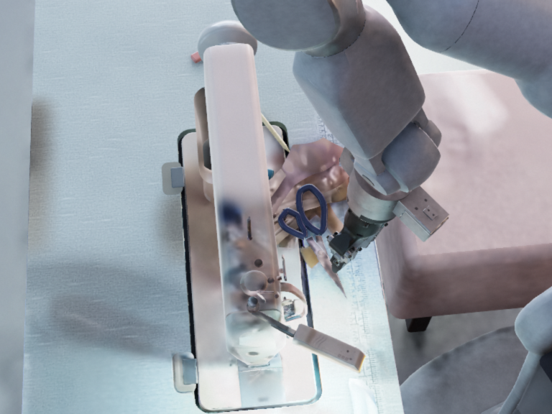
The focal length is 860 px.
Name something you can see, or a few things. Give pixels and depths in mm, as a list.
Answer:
- white sewing machine (233, 212): 1106 mm

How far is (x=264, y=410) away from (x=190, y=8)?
759 millimetres

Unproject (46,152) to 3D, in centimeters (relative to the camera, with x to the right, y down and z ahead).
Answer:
(-38.5, -9.2, 142.6)

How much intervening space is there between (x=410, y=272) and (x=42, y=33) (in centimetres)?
81.5

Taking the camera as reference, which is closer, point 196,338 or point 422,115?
point 422,115

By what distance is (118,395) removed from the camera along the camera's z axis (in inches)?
48.39

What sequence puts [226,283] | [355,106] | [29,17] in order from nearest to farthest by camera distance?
[355,106], [226,283], [29,17]

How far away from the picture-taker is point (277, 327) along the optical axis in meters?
1.031

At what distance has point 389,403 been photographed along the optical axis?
122.9cm

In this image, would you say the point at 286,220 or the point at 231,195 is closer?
the point at 231,195

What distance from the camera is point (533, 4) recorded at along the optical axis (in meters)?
0.736

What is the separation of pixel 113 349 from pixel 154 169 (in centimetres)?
31.3

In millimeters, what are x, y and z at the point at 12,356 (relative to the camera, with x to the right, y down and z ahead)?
(-616, 349, 1989)

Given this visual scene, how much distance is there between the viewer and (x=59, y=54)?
152.5cm

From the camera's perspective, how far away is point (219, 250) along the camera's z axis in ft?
3.704

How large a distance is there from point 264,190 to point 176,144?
357 mm

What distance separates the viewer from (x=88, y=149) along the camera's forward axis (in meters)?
1.429

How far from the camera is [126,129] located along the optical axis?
1449mm
